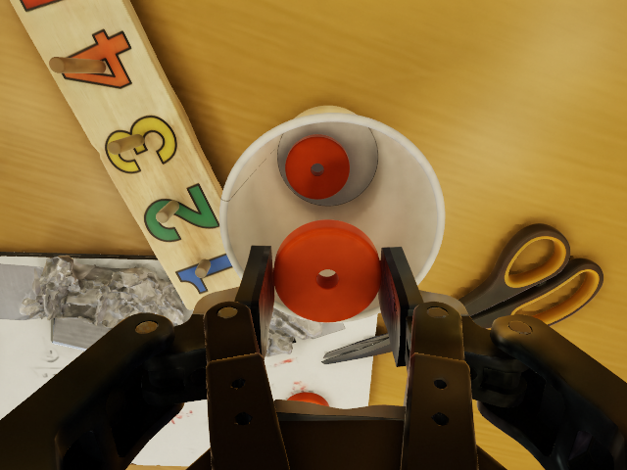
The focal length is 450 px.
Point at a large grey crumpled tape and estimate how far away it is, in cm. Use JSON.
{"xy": [121, 288], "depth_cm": 28.9}
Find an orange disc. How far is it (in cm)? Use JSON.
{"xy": [356, 294], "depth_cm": 15.5}
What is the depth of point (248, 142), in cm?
27.0
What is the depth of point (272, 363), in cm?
33.4
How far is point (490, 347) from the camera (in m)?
0.110
